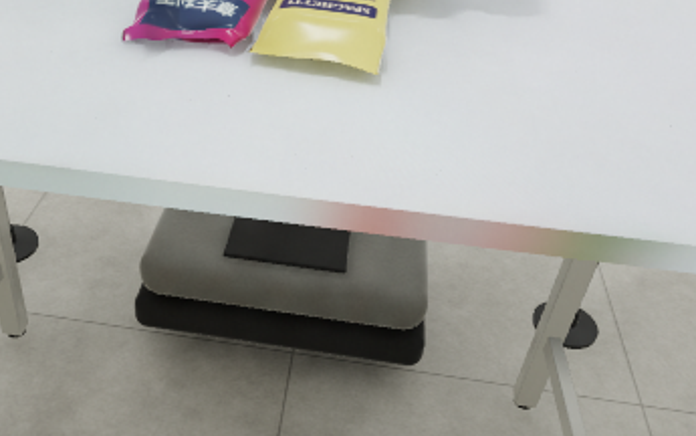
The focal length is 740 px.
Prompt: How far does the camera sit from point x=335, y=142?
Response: I'd estimate 458 millimeters.

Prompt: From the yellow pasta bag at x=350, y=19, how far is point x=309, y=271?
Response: About 683 millimeters apart.

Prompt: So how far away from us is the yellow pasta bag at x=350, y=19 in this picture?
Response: About 539 millimeters from the camera.

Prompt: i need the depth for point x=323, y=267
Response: 1182 millimeters or so.

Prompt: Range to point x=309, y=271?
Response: It's about 1180 millimeters away.

